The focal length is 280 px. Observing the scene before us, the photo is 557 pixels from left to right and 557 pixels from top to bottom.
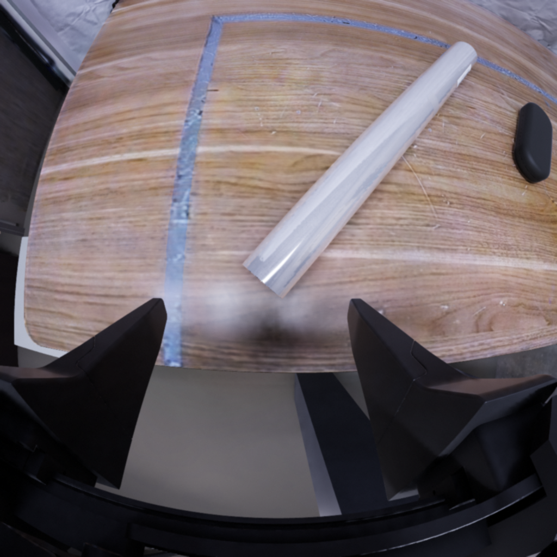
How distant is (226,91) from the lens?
0.265 m

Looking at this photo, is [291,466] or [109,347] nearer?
[109,347]

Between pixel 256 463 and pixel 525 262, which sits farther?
pixel 256 463

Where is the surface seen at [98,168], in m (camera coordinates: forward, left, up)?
(0.257, 0.206, 0.126)

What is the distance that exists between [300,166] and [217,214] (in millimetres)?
94

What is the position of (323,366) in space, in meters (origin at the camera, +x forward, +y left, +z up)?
(0.252, -0.043, -0.082)

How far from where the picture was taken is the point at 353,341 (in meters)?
0.102

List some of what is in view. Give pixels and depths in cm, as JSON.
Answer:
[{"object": "black glasses case", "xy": [528, 157], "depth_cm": 24.2}]

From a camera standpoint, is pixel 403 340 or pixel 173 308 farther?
pixel 173 308

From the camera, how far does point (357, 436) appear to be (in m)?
0.515

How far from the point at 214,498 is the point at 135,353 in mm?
1464

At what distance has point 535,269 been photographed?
264 millimetres

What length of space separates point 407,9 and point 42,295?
696 millimetres

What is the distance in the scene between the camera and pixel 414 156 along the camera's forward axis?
0.873 feet

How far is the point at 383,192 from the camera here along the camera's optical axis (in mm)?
263

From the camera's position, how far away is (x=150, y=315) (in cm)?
9.6

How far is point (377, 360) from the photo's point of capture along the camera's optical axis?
0.081 m

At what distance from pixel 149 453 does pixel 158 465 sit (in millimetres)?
76
